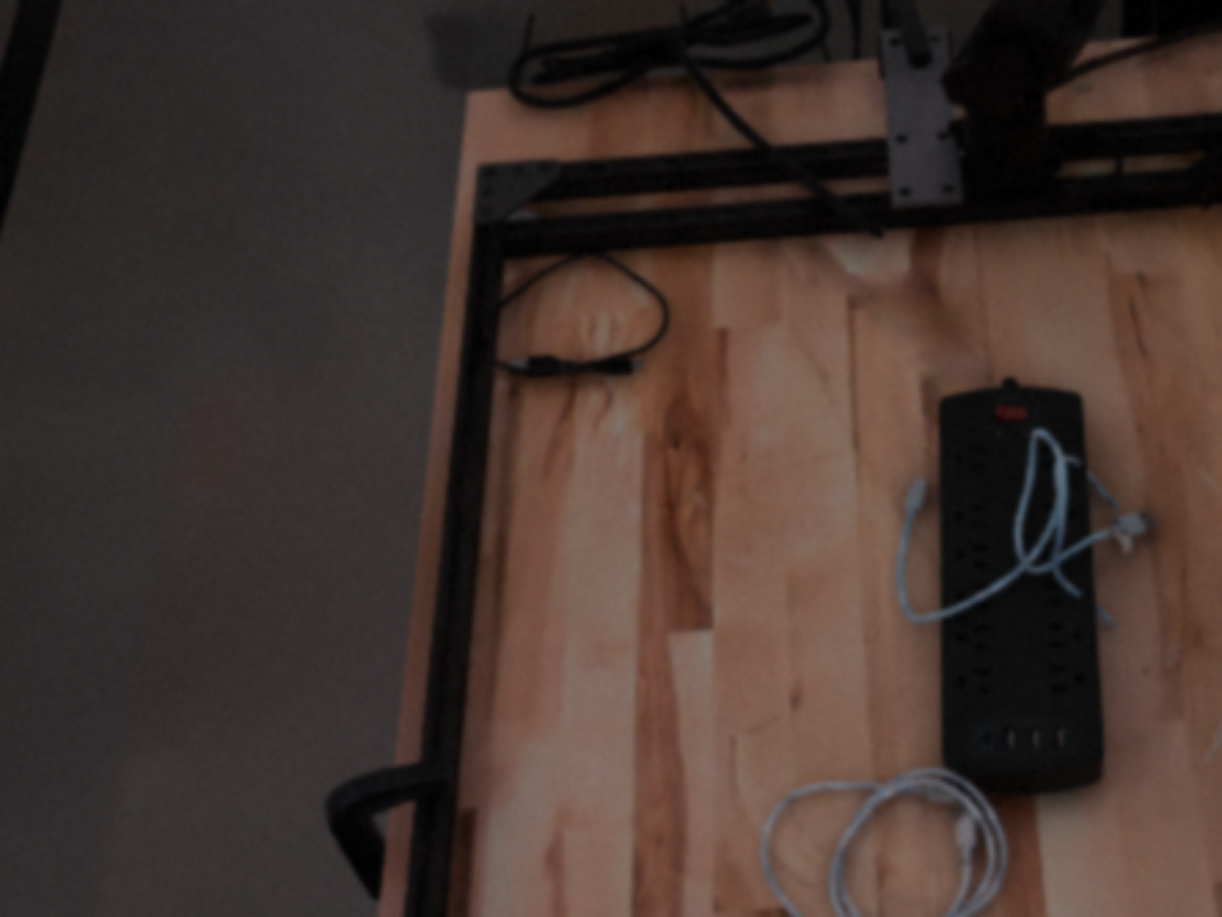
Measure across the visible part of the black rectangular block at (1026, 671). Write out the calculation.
Real size ≈ 9.2 cm
Endpoints: (941, 677), (1100, 667)
Size in the image = √((1100 − 941)² + (677 − 667)²) = 159 px
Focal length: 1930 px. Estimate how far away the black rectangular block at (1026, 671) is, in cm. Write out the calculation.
Distance = focal length × real size ÷ size in the image = 1930 × 9.2 ÷ 159 = 111.7 cm
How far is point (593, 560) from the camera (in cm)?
121.9
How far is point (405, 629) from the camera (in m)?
2.244
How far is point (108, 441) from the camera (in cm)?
243.3
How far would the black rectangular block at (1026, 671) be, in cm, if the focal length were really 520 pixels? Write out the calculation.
Distance = focal length × real size ÷ size in the image = 520 × 9.2 ÷ 159 = 30.1 cm
